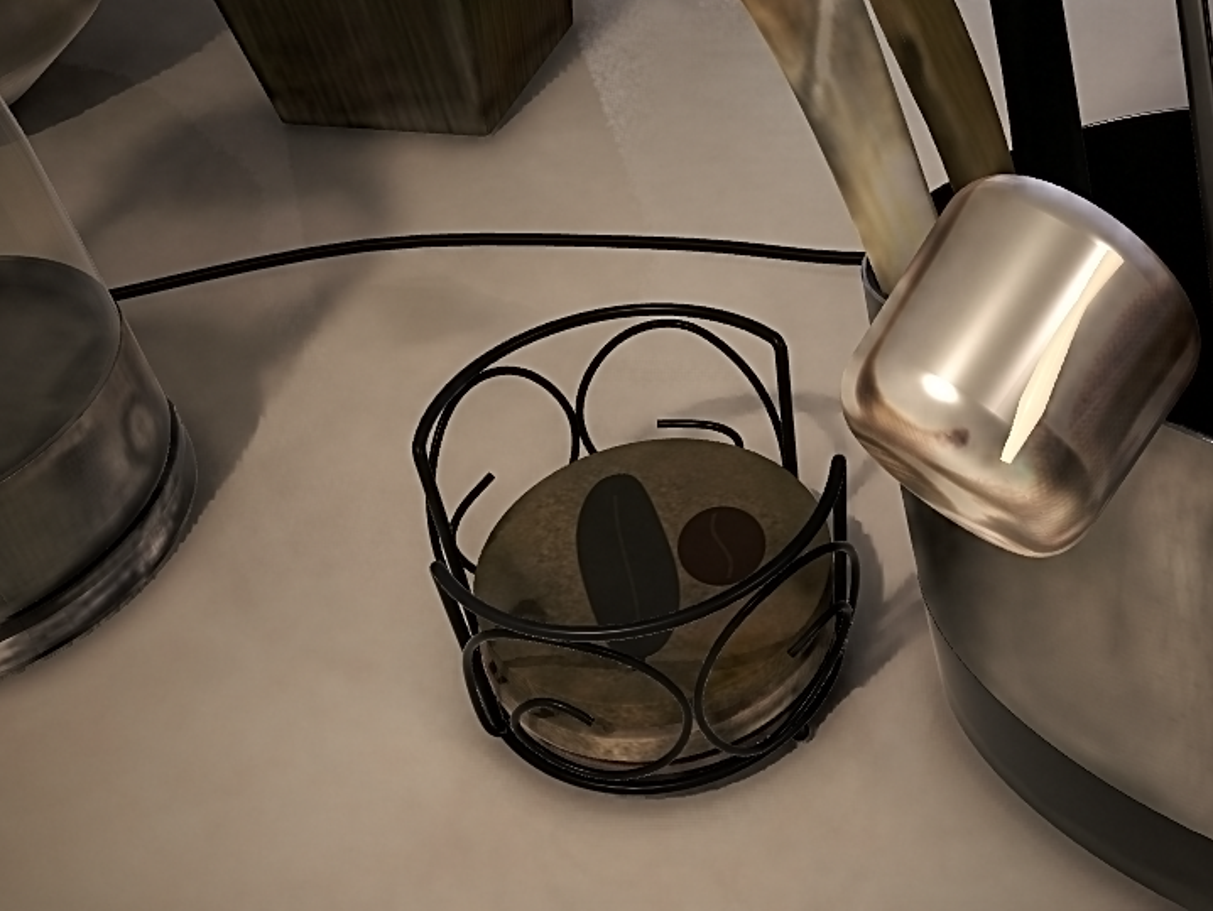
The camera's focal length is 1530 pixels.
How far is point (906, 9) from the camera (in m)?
0.343
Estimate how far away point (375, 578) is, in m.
0.490
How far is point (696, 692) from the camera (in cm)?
37.8
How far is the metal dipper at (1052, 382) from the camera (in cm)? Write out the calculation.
Real size ≈ 4.8 cm
Endpoints: (898, 279), (1146, 445)
Size in pixels = √((1146 - 898)² + (445 - 279)²) = 298 px
Depth = focal length × real size / size in pixels = 1530 × 4.8 / 298 = 24.6 cm
